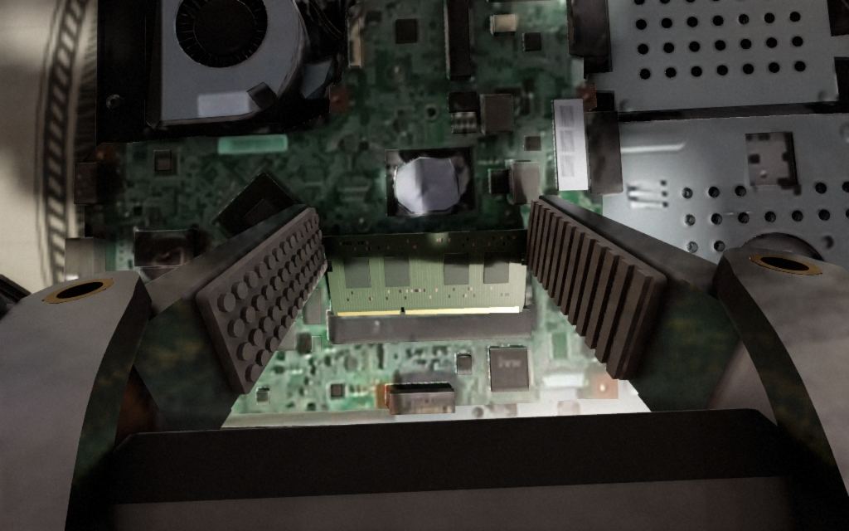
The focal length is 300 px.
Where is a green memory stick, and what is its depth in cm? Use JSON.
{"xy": [383, 277], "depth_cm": 10.3}
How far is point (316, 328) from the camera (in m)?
0.109
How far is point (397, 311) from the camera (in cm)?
10.6
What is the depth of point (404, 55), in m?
0.114
